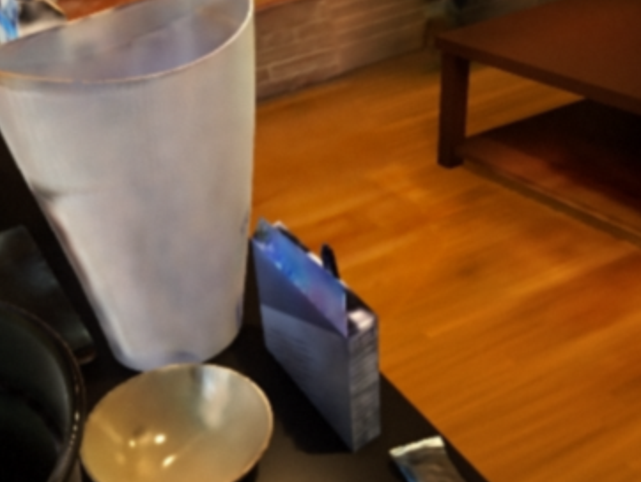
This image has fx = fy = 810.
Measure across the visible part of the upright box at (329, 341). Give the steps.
Physical span ≈ 20.5 cm
Opposite edges: (253, 232), (378, 412)
Apparent span = √((378 - 253)² + (412 - 232)²) = 219 px
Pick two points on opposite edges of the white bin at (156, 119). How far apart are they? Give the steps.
Physical span ≈ 35.3 cm
Opposite edges: (104, 10), (213, 356)
Apparent span = √((213 - 104)² + (356 - 10)²) = 363 px
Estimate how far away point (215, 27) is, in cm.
77.9
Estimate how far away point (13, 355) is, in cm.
49.9
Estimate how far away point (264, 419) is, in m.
0.71
